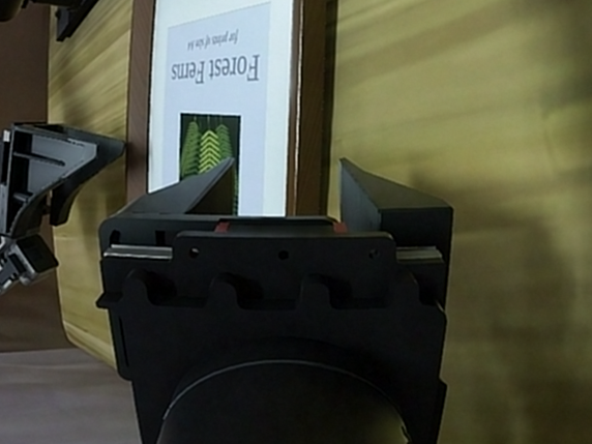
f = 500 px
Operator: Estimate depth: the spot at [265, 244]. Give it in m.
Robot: It's about 0.111 m away.
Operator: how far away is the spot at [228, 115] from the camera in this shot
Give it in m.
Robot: The spot at [228, 115] sits about 0.338 m away.
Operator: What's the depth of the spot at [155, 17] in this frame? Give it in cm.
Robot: Estimated at 41.2 cm.
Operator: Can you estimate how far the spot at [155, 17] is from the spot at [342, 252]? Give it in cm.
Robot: It's about 38.0 cm.
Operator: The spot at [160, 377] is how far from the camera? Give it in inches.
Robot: Approximately 4.6 in.
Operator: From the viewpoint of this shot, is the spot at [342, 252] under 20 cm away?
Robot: yes
